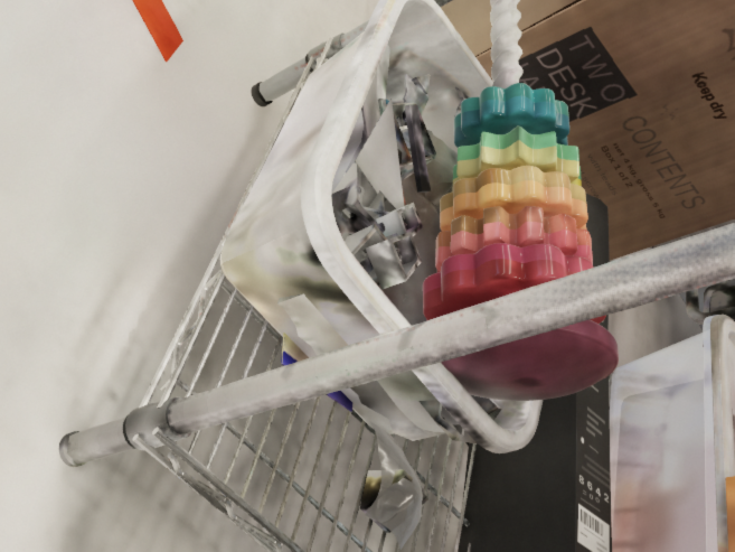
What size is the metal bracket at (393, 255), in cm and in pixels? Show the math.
Actual size ≈ 3.3 cm
Endpoints: (388, 239), (403, 281)
Apparent size = √((403 - 388)² + (281 - 239)²) = 45 px
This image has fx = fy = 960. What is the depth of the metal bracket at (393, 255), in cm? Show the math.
Depth = focal length · actual size / apparent size = 960 · 3.3 / 45 = 70.4 cm
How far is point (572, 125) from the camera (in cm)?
135.7
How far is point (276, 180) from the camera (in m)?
0.791
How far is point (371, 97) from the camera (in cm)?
81.2
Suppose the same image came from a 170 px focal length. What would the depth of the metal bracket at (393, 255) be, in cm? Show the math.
Depth = focal length · actual size / apparent size = 170 · 3.3 / 45 = 12.5 cm
